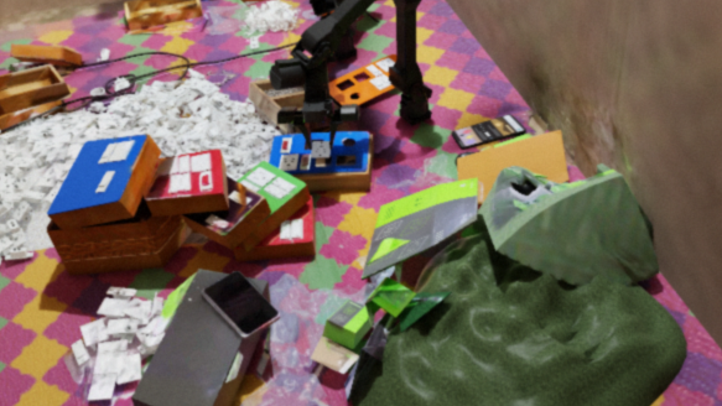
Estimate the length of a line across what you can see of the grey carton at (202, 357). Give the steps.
Physical size ~ 16.1 cm
Endpoints: (162, 340), (243, 374)
Apparent size = sqrt((243 - 162)**2 + (374 - 340)**2) = 88 px
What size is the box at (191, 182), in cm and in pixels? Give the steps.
Physical size ~ 16.3 cm
Endpoints: (147, 186), (226, 179)
Apparent size = sqrt((226 - 147)**2 + (186 - 179)**2) = 79 px
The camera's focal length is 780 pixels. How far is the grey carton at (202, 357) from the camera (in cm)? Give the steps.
Depth = focal length * physical size / apparent size = 780 * 16.1 / 88 = 142.7 cm
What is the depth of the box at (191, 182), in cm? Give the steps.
Depth = focal length * physical size / apparent size = 780 * 16.3 / 79 = 160.9 cm
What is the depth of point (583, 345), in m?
1.397
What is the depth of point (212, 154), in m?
1.678
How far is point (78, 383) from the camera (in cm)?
148.2
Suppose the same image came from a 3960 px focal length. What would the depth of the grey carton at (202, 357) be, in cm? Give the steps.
Depth = focal length * physical size / apparent size = 3960 * 16.1 / 88 = 724.5 cm
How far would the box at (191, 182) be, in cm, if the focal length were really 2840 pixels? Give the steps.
Depth = focal length * physical size / apparent size = 2840 * 16.3 / 79 = 586.0 cm
